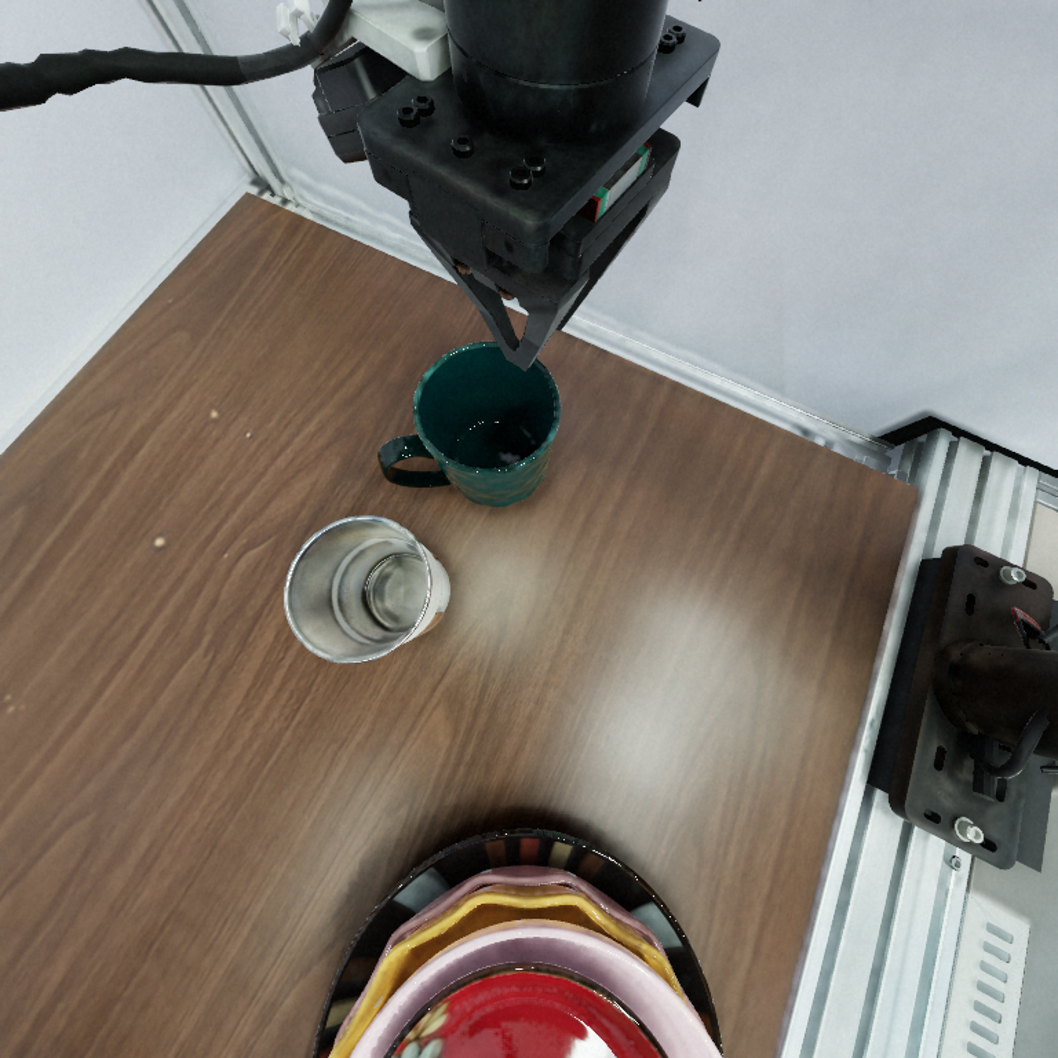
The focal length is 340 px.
[request] How wide is the cup @ <393, 599> from the gripper's point of view, in centimetres?
[reply] about 8.0 centimetres
